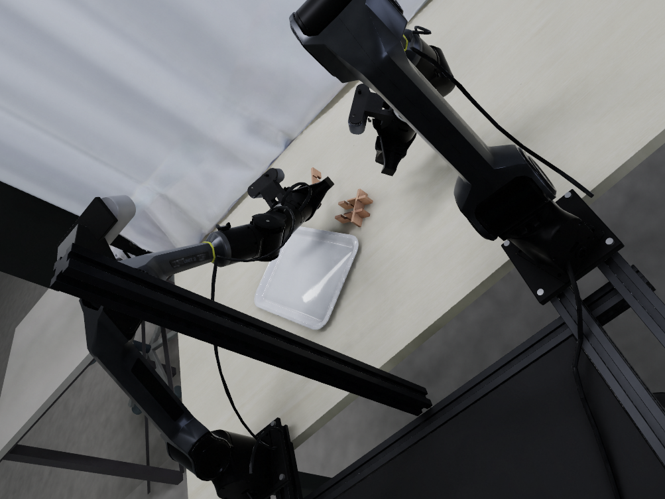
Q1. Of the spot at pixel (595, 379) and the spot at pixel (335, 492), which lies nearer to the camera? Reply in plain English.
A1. That would be the spot at pixel (595, 379).

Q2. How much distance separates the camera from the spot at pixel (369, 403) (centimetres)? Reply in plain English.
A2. It's roughly 183.7cm from the lens.

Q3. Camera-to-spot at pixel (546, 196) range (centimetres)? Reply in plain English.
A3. 60.5cm, roughly.

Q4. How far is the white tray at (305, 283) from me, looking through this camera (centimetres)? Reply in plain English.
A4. Depth: 109.4cm.

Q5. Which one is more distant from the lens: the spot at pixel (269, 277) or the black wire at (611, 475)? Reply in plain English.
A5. The farther one is the spot at pixel (269, 277).

